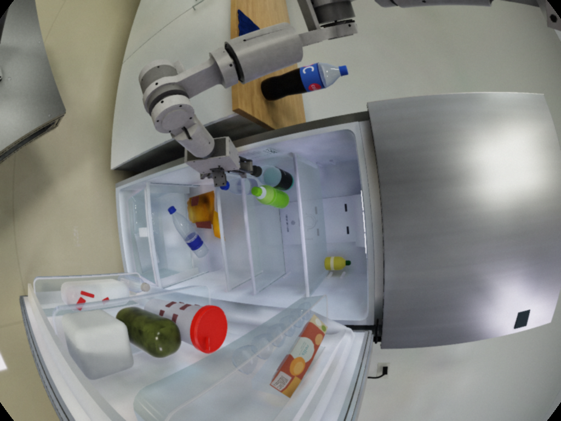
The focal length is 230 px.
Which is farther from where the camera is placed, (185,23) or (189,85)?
(185,23)

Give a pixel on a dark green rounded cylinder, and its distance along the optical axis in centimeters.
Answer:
(161, 335), 32.4 centimeters

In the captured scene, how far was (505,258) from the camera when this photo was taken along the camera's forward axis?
318 mm

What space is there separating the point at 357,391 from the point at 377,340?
0.809ft

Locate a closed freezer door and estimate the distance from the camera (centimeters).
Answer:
(495, 206), 32.8 centimeters

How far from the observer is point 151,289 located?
738mm

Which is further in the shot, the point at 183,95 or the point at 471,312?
the point at 471,312

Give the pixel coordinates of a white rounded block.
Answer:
(99, 353)

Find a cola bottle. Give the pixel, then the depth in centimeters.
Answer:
(276,88), 66.1 centimeters

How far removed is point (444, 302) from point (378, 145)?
360 mm

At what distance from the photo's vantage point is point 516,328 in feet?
0.98

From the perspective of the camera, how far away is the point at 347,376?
293mm

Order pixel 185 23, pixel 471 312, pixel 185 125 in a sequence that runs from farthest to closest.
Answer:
1. pixel 185 23
2. pixel 471 312
3. pixel 185 125

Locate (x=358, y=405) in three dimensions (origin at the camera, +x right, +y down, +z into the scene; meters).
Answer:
(0.105, 0.264, 0.227)

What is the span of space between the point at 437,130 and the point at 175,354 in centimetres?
71.6

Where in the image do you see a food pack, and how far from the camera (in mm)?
(297, 353), 331 mm

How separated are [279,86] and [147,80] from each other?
49.1 centimetres

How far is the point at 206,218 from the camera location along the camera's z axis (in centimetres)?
108.9

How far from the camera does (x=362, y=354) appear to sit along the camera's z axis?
36.0cm

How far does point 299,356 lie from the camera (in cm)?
32.7

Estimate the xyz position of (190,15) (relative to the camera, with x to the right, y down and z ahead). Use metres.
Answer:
(-0.374, -0.816, 0.687)

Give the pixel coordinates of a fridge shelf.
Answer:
(307, 167)

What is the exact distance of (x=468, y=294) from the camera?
35.8 centimetres
